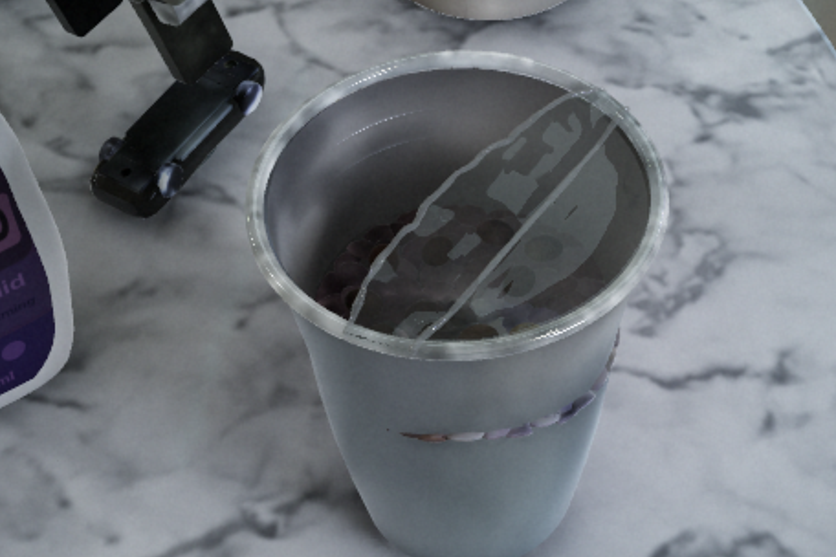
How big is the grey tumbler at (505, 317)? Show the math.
Real size ~ 12.0 cm
Opposite edges: (392, 60), (578, 481)
Apparent size = sqrt((578 - 392)**2 + (481 - 60)**2) = 460 px
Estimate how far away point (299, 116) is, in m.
0.367
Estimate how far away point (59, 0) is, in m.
0.494
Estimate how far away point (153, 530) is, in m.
0.429
